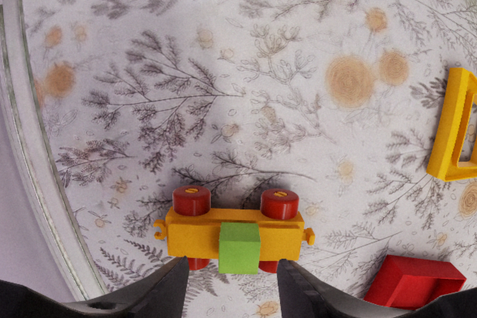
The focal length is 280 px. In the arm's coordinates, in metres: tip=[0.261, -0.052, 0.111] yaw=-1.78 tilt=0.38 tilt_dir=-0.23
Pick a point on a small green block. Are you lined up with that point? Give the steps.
Small green block: at (242, 257)
Spot straight below the gripper: (233, 198)
Offset right in the picture ≈ 0.006 m
Offset up in the picture ≈ -0.017 m
Picture right, in the arm's axes = (cos(yaw), sin(yaw)) = (cos(-1.78), sin(-1.78)) = (-0.208, -0.978)
Picture up, in the arm's axes = (-sin(yaw), cos(yaw)) = (0.978, -0.208)
Move = offset right * picture right + offset up * picture up = 0.006 * (-0.208, -0.978) + (-0.017) * (0.978, -0.208) = (-0.018, -0.002) m
New position = tip + move = (0.261, -0.052) + (-0.018, -0.002) = (0.243, -0.054) m
Distance to move = sqrt((-0.018)^2 + (-0.002)^2) = 0.018 m
Lined up (within 0.02 m)? 0.018 < 0.02, so yes
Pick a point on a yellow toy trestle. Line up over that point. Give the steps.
Yellow toy trestle: at (451, 149)
Spot straight below the gripper: (233, 198)
Offset right in the picture ≈ 0.177 m
Offset up in the picture ≈ 0.048 m
Picture right, in the arm's axes = (cos(yaw), sin(yaw)) = (cos(-1.78), sin(-1.78)) = (-0.208, -0.978)
Picture up, in the arm's axes = (-sin(yaw), cos(yaw)) = (0.978, -0.208)
Move = offset right * picture right + offset up * picture up = 0.177 * (-0.208, -0.978) + 0.048 * (0.978, -0.208) = (0.010, -0.183) m
New position = tip + move = (0.261, -0.052) + (0.010, -0.183) = (0.271, -0.235) m
Distance to move = sqrt(0.010^2 + (-0.183)^2) = 0.183 m
Lined up before moving (within 0.02 m)? 0.183 >= 0.02, so no
